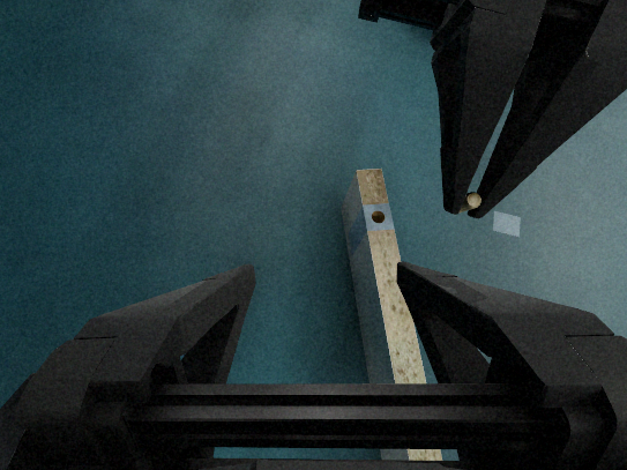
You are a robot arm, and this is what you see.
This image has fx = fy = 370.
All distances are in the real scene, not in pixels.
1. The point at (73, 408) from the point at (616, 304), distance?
13 inches
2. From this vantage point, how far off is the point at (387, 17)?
7 inches
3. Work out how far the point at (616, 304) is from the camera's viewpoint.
11 inches
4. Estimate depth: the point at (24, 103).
11 inches
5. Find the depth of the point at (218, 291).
5 inches
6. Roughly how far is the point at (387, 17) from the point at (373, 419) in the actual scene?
7 inches
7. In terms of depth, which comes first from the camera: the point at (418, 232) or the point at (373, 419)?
the point at (373, 419)
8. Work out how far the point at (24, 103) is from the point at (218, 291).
11 inches
